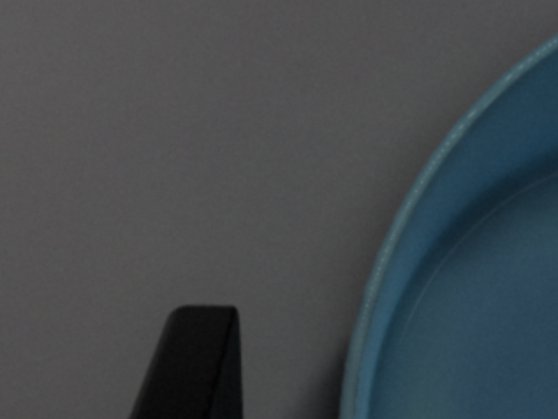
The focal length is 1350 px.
From where the picture was taken, the surface at (535, 29) is about 8.3 inches away.
The range from the camera to the surface at (486, 0) is 8.3 inches.
Comparing how far the surface at (460, 129) and the surface at (266, 208) are from the camera, the nearer is the surface at (460, 129).
Of the surface at (308, 194) and the surface at (206, 393), the one farther from the camera is the surface at (308, 194).
From where the picture was taken, the surface at (400, 131) is about 8.1 inches away.
Between the surface at (460, 129) and the surface at (400, 131), the distance is 2.0 inches.
The Euclidean distance from the surface at (535, 29) to the surface at (308, 194) measures 1.8 inches.
